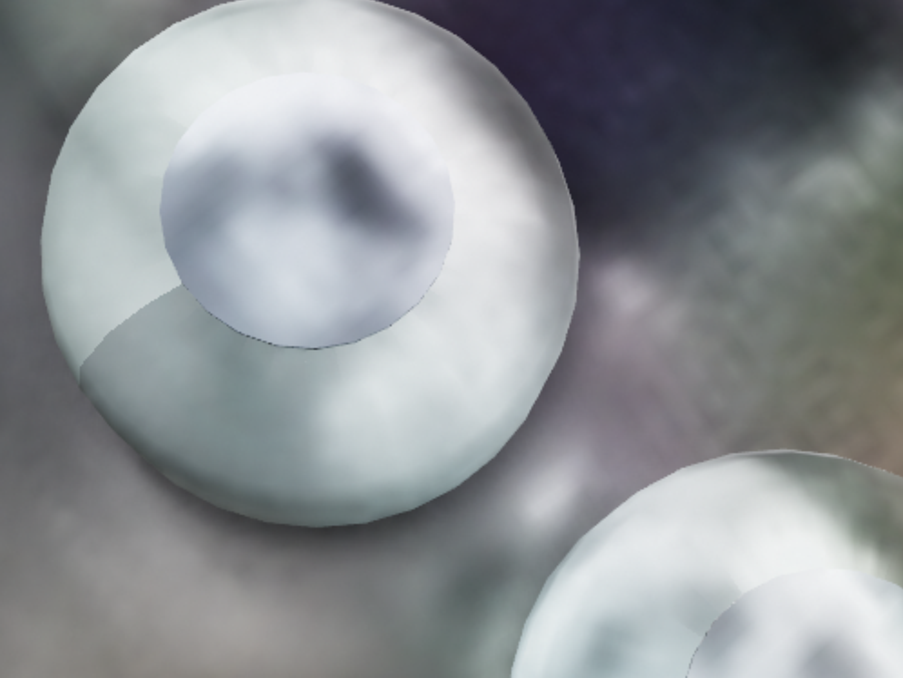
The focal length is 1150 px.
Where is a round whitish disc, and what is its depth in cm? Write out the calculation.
Pixel: (291, 318)
Endpoints: (119, 63), (502, 445)
Size in the image = sqrt((502 - 119)**2 + (445 - 63)**2) = 541 px
True size ~ 6.5 cm
Distance = focal length * true size / size in the image = 1150 * 6.5 / 541 = 13.8 cm
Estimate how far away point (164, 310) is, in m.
0.131
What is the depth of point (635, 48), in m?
0.174
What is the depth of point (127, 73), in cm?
14.0
